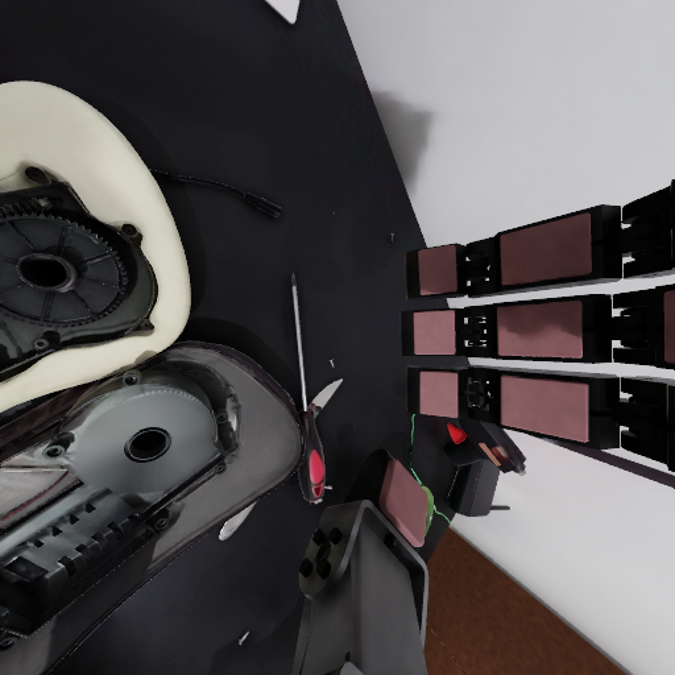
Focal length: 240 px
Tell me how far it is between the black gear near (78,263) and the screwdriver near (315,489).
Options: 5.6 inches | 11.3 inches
11.3 inches
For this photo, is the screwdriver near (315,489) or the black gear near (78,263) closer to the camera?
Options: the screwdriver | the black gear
the black gear
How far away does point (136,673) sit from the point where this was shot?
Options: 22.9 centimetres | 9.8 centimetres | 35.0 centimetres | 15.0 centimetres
22.9 centimetres
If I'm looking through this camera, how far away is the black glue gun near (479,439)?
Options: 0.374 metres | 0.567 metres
0.374 metres
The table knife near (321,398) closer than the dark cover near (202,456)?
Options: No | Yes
No
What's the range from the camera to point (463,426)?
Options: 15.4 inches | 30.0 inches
15.4 inches
